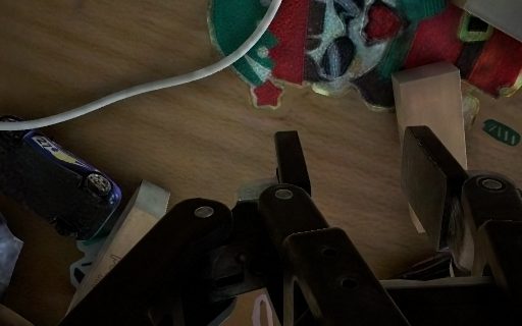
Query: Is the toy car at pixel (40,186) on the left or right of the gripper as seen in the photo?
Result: Left
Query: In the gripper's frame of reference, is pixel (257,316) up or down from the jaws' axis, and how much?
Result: Down 131 millimeters
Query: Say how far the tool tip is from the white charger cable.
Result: Approximately 96 millimeters
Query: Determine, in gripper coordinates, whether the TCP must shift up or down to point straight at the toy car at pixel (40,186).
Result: Down
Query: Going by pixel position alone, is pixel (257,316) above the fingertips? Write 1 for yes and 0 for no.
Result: 0
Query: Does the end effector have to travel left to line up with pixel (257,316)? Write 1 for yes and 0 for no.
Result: 1
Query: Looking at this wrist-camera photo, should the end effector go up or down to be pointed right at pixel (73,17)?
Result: Up
